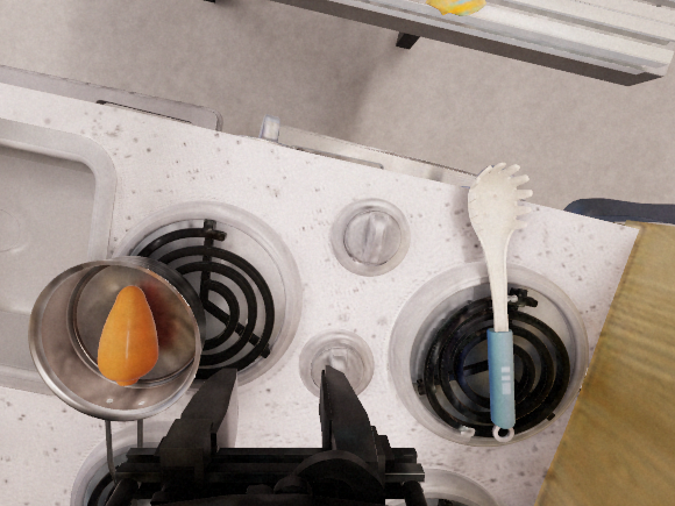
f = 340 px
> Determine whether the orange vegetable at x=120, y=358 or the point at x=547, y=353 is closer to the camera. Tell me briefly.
Should be the orange vegetable at x=120, y=358.
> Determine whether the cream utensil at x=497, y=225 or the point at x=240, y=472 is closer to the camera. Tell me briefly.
Should be the point at x=240, y=472.
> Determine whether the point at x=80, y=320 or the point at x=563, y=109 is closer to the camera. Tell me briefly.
Should be the point at x=80, y=320.
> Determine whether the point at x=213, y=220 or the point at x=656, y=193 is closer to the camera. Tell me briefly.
Should be the point at x=213, y=220.
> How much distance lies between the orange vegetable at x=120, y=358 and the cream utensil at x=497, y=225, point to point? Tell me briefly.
About 24.2 centimetres.
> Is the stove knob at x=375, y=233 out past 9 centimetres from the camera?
Yep
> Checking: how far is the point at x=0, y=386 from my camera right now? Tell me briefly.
Estimated at 22.8 centimetres.
